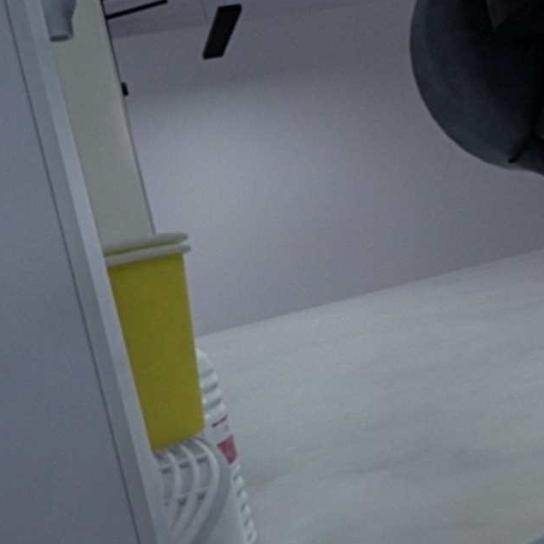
How far is point <535, 163> from where the picture was taken (inches)? Roughly is fine. Reply in plain English. The depth of point <535, 163> is 16 inches.
what depth is point <18, 171> at
Report lengths in inches. Roughly is fine. Reply in plain English. Point <18, 171> appears at a camera distance of 7 inches.
Checking: how far is point <38, 102> from my camera right now (inches)? Roughly is fine. Reply in plain English. The depth of point <38, 102> is 7 inches.
how far between point <85, 486> and point <9, 128>
Report lengths in inches. Roughly is fine. Reply in plain English. In the real scene, point <85, 486> and point <9, 128> are separated by 3 inches, point to point.
What distance is there between point <535, 163> and point <38, 102> (inches)? Roughly is fine. Reply in plain English. The vector from point <535, 163> to point <38, 102> has a length of 12 inches.
Depth estimate for point <21, 98>, please. Report lengths in inches. Roughly is fine. Reply in plain English. The camera is separated from point <21, 98> by 7 inches.
